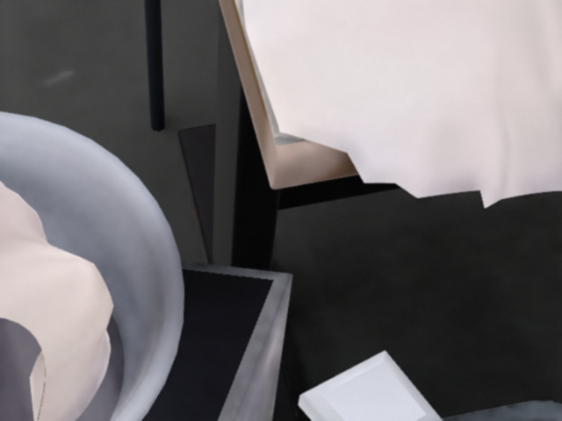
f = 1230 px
depth at the surface at <86, 109> (metres):
1.57
the surface at <86, 109> distance from the surface at <433, 402> (metres):
0.57
nearest to cam (the surface at <433, 402>|the surface at <446, 22>):
surface at <446, 22>
the surface at <350, 152> range from camera (metres):
0.63
camera-to-surface at <470, 296> distance (metres):
1.46
the surface at <14, 337> camera distance (metres):
0.80
viewer distance to the surface at <474, 235> (metres):
1.51
